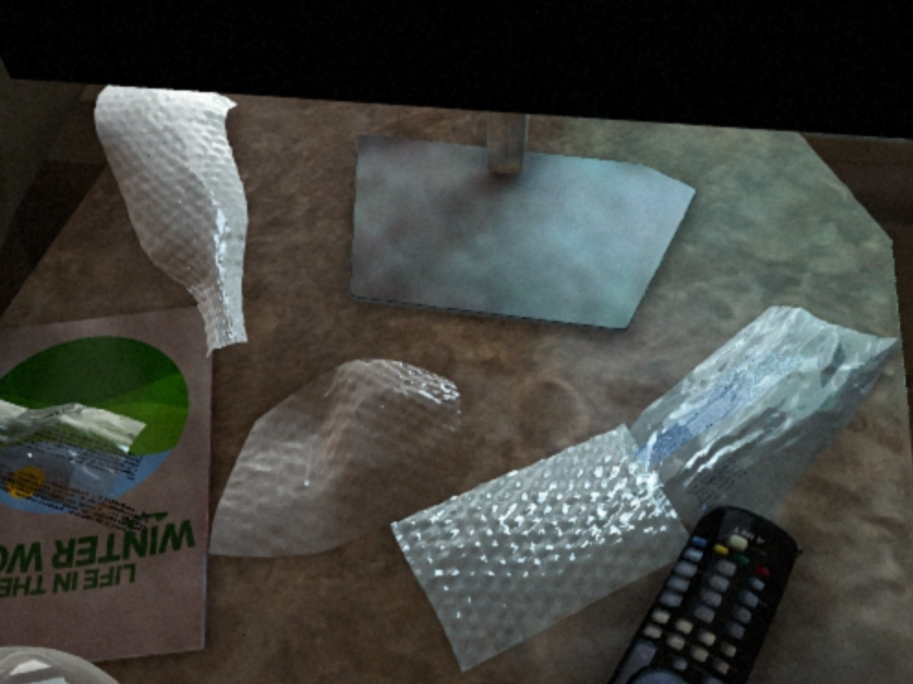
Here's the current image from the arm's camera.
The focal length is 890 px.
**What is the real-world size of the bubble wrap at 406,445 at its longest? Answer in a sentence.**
From one end to the other, the bubble wrap at 406,445 is roughly 134 millimeters.

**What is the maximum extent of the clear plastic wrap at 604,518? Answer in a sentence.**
Tip to tip, the clear plastic wrap at 604,518 measures about 115 millimeters.

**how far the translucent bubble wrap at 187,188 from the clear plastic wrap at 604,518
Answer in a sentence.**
As the crow flies, the translucent bubble wrap at 187,188 to the clear plastic wrap at 604,518 is 332 millimeters.

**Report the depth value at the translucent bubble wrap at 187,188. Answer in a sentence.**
The distance from the camera to the translucent bubble wrap at 187,188 is 564 millimeters.

